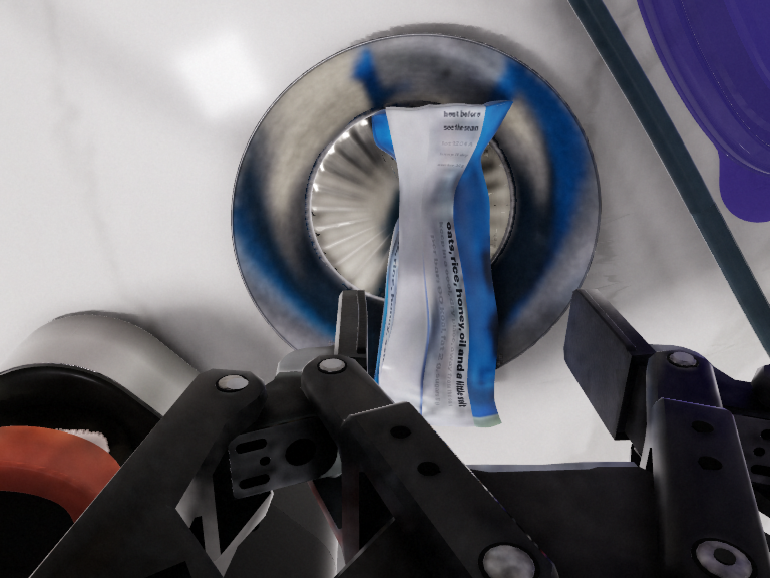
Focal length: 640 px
With respect to the fingers, the cable is located on the right.
For alignment with the surface at (x=142, y=7), the direction of travel is left.
In the left-right direction, the surface at (x=728, y=257) is displaced from the claw by 97 mm to the right.
In the left-right direction, the surface at (x=184, y=250) is displaced from the claw by 98 mm to the left.
The approach-axis offset between the TCP and the candy bar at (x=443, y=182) is 67 mm.
In the end effector's frame, the cable's up/down displacement from the approach line is 59 mm up.
